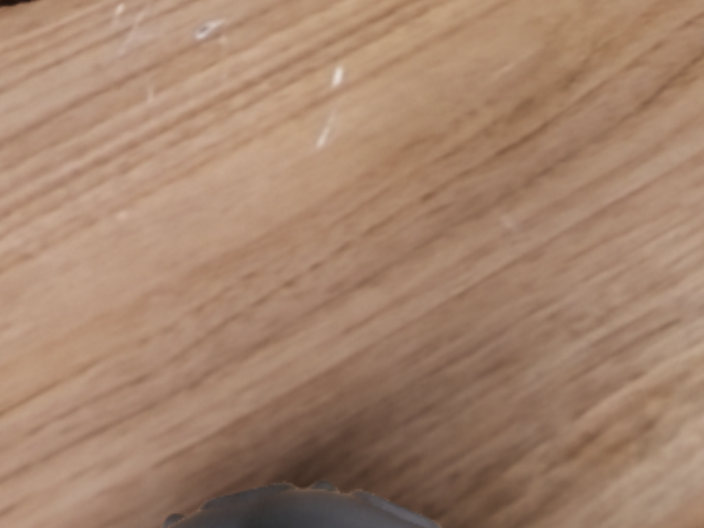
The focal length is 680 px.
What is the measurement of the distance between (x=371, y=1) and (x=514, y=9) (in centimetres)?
3.6

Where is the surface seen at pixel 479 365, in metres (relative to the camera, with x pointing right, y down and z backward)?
(0.025, 0.020, -0.136)

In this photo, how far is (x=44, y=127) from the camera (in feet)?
0.507

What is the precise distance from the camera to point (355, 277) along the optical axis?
14.2cm

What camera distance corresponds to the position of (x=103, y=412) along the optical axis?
127mm

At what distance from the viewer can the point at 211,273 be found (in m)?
0.141

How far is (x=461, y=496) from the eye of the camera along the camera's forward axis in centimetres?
12.5

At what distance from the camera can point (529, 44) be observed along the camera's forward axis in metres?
0.172

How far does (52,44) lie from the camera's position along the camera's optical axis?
165mm

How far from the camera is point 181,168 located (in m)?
0.152

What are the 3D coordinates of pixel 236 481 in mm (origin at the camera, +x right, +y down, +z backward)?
(-22, 41, -123)

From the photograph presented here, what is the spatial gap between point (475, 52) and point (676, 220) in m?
0.061

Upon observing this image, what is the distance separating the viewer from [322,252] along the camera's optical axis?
144mm

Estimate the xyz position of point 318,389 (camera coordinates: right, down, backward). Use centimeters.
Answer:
(-0.7, 2.5, -13.2)
